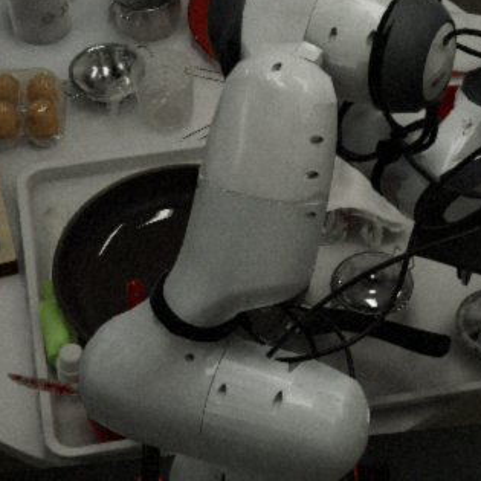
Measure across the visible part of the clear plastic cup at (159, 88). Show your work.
True span ≈ 10.6 cm
Edges: (111, 83), (193, 93)
Apparent span = √((193 − 111)² + (93 − 83)²) = 83 px
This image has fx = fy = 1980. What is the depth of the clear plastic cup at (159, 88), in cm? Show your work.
Depth = focal length × true span / apparent span = 1980 × 10.6 / 83 = 252.9 cm
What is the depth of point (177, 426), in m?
1.656
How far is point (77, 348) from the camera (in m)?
2.281
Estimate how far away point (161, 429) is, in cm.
166.3
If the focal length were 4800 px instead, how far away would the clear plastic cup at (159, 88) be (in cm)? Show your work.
Depth = focal length × true span / apparent span = 4800 × 10.6 / 83 = 613.0 cm
